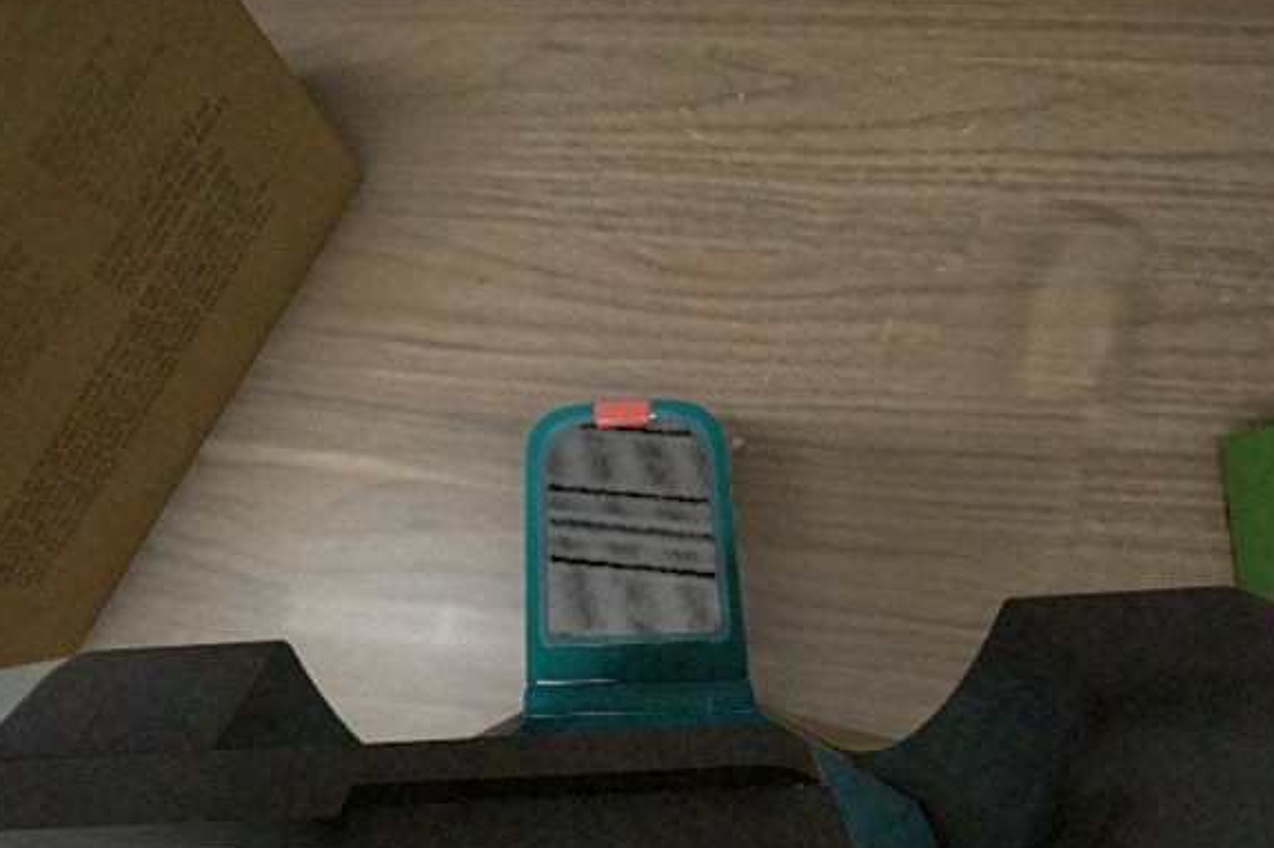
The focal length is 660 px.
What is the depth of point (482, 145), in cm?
24.9
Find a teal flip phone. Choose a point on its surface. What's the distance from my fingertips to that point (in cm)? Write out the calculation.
Where the fingertips would meet: at (634, 721), depth ≈ 15.7 cm
Teal flip phone: at (602, 604), depth ≈ 15.2 cm
Ahead = object depth - fingertip depth = 15.2 - 15.7 = -0.5 cm
Right of the fingertips ≈ -0.8 cm
Down from the fingertips ≈ -2.9 cm
Total distance = √(ahead² + right² + down²) = √((-0.5)² + (-0.8)² + (-2.9)²) = 3.0 cm
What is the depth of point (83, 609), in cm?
22.4
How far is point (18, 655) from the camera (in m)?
0.21
